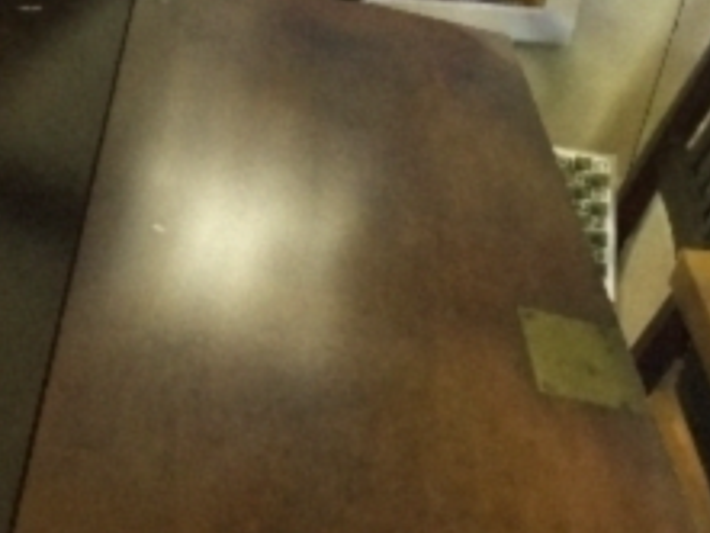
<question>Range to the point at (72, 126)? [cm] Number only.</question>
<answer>80.0</answer>
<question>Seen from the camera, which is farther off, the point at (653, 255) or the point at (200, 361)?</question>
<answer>point at (653, 255)</answer>
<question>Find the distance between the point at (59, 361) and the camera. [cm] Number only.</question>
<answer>60.8</answer>
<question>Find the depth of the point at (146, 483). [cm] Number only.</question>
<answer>56.0</answer>
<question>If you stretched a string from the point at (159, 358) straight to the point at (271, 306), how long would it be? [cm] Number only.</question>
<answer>8.8</answer>
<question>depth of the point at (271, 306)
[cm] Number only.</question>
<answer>69.9</answer>
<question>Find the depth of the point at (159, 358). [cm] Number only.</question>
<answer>63.4</answer>
